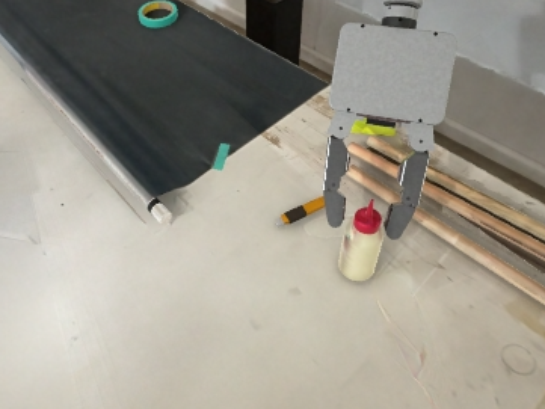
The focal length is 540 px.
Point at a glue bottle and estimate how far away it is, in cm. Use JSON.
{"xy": [354, 267], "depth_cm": 76.3}
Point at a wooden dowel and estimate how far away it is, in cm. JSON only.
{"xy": [435, 192], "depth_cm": 86.4}
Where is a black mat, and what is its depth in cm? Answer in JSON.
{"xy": [162, 110], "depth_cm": 108.8}
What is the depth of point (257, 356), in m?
0.721
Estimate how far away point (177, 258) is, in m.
0.839
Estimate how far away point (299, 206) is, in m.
0.880
